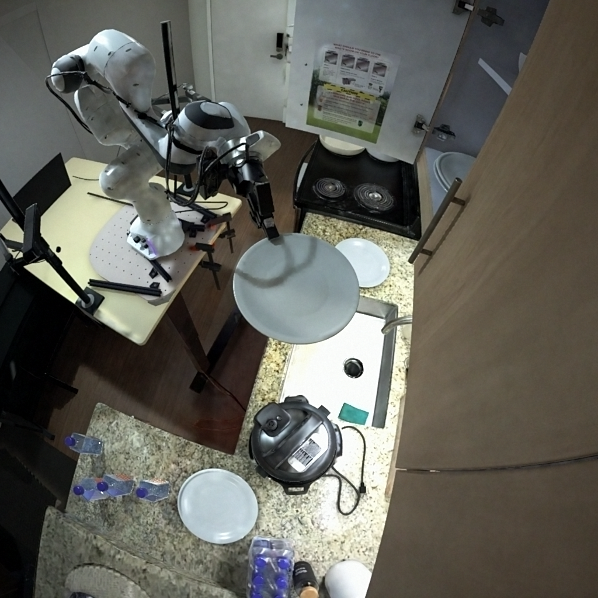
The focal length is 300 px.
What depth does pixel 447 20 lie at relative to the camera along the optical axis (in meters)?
0.418

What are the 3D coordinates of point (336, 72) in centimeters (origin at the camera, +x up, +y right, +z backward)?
(59.0, 9.7, -63.7)

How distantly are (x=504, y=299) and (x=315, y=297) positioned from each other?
1.086 feet

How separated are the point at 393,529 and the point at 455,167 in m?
0.805

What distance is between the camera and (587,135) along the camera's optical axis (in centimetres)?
14.1

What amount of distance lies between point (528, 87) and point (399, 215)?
1248 mm

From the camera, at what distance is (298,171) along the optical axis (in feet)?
5.299

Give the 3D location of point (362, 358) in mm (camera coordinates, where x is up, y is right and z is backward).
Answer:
(-259, 275, -1282)

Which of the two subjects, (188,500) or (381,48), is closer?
(381,48)

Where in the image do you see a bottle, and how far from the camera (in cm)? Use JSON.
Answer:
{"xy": [160, 489], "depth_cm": 73.5}

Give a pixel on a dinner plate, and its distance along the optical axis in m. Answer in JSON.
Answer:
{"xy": [209, 507], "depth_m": 0.799}

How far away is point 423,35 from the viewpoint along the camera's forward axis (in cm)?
47.5

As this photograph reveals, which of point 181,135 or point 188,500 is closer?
point 181,135

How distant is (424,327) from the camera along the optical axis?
46.8cm

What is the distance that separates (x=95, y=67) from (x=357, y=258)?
1.195 meters

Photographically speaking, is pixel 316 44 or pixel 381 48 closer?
pixel 381 48

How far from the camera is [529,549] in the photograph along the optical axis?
0.375 ft

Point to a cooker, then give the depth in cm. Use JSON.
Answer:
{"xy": [306, 430], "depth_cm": 69.9}

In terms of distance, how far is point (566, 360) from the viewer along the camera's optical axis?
155 millimetres

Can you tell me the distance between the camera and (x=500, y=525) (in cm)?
15.6
